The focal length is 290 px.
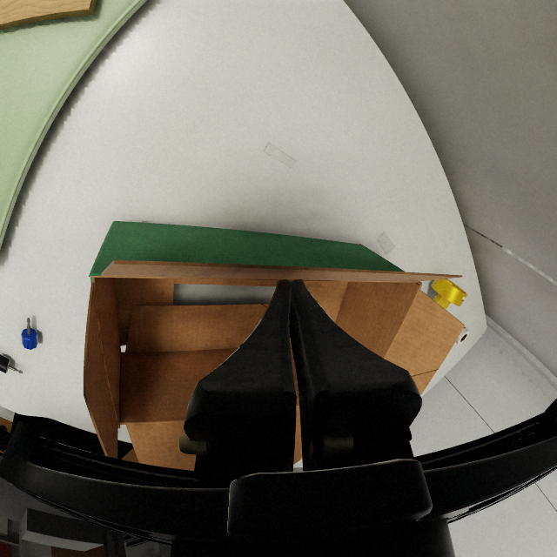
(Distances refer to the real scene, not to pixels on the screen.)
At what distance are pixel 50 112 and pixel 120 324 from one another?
0.591ft

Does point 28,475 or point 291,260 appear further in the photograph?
point 291,260

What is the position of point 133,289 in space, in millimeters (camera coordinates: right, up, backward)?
(-119, -9, -216)

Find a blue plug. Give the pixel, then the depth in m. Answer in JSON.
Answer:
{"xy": [27, 336], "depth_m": 0.197}

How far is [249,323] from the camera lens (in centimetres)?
27.9

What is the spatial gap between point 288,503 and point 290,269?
0.293ft

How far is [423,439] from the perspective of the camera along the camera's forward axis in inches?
24.04

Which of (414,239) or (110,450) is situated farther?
(414,239)

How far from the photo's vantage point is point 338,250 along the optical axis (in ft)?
0.799

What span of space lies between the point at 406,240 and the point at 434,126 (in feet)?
0.464

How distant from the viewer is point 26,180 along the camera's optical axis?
0.496 ft

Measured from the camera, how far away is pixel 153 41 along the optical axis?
0.139m

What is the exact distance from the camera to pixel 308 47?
17.6cm

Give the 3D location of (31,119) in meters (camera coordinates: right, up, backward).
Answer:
(-0.177, 0.114, -0.129)

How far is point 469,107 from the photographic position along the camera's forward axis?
0.598ft

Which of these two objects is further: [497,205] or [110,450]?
[497,205]

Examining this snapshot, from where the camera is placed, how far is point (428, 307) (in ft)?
0.723

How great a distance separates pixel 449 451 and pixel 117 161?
241 millimetres
